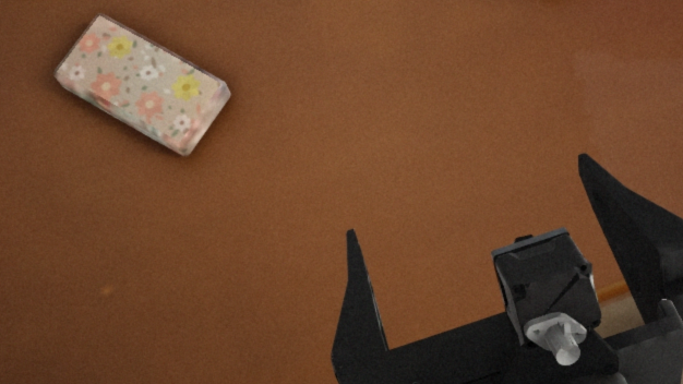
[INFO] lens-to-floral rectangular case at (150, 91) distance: 0.756 m
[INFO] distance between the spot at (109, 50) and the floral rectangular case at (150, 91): 0.042 m
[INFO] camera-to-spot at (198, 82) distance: 0.755 m
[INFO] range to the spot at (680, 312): 0.444 m
